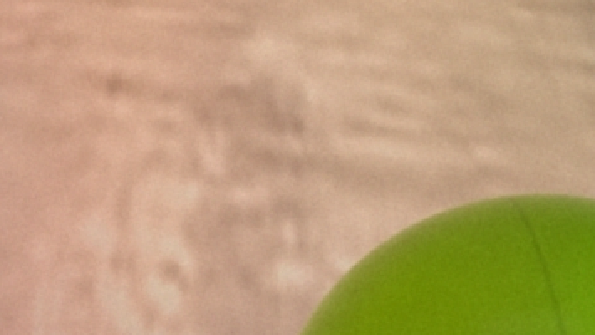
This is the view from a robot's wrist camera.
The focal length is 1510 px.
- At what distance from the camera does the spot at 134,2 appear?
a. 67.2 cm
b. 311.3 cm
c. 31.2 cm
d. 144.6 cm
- c
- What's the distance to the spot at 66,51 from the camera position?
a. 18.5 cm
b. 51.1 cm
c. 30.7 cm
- c
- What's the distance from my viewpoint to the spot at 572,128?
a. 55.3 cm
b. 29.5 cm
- b
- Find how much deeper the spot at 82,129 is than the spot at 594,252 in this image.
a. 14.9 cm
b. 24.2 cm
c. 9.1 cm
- a
